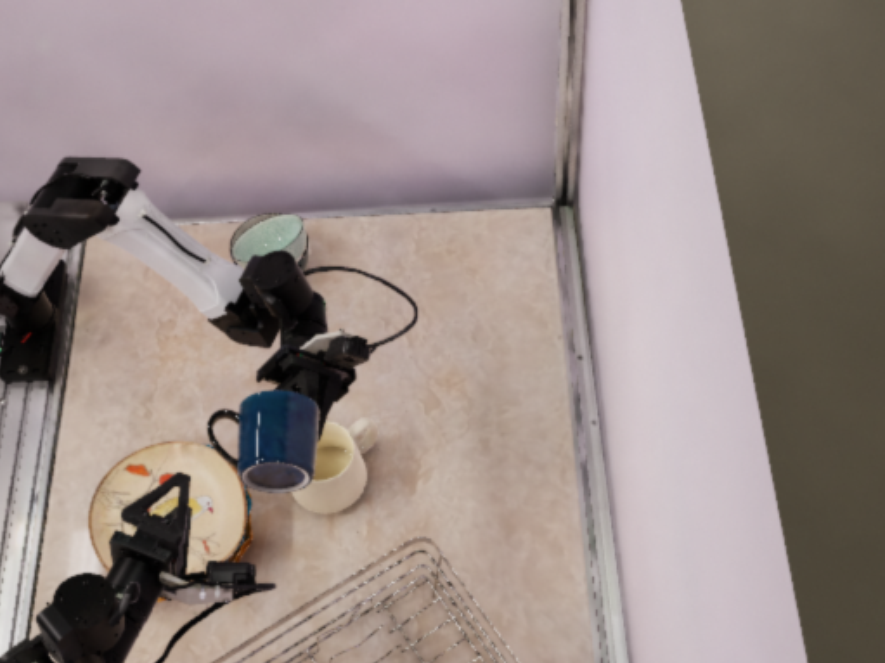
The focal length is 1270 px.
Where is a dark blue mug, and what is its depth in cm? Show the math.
Pixel: (262, 445)
Edge pixels: (209, 441), (316, 441)
Apparent size = 316 − 209 = 107 px
Actual size ≈ 11.7 cm
Distance = focal length × actual size ÷ apparent size = 1270 × 11.7 ÷ 107 = 138.9 cm
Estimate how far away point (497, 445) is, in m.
1.723
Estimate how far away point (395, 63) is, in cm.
173.7
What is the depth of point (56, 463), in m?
1.713
